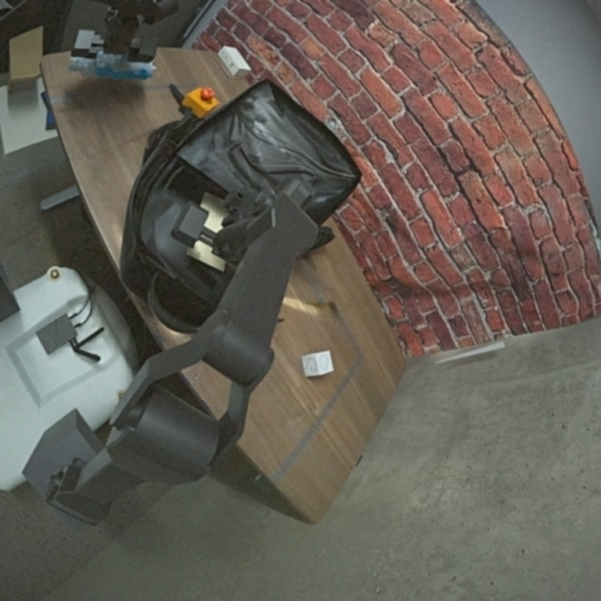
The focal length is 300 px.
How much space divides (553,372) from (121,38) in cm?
130.0

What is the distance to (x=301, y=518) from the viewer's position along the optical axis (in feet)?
2.272

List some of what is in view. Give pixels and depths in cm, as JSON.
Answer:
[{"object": "small white block", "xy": [319, 359], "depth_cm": 72.5}, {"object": "white box", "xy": [234, 64], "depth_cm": 83.0}]

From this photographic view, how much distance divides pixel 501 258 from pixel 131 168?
1.038 meters

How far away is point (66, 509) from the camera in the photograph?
0.250 meters

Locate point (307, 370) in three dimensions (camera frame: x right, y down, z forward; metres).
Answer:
(0.017, 0.178, 0.741)

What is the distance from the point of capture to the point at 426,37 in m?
0.561

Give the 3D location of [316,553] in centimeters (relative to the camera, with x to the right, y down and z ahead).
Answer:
(4.0, 62.9, 55.2)

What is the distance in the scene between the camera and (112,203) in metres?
0.502

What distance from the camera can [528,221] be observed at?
2.138ft

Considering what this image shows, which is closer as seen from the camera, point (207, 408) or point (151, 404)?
point (151, 404)

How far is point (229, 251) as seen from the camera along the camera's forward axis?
0.413 meters

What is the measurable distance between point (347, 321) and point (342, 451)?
1.306ft

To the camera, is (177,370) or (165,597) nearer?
(177,370)

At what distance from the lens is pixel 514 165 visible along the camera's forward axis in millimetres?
625

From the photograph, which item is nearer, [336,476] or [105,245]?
[105,245]

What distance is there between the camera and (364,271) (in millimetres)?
1076

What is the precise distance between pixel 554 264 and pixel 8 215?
216.0 cm
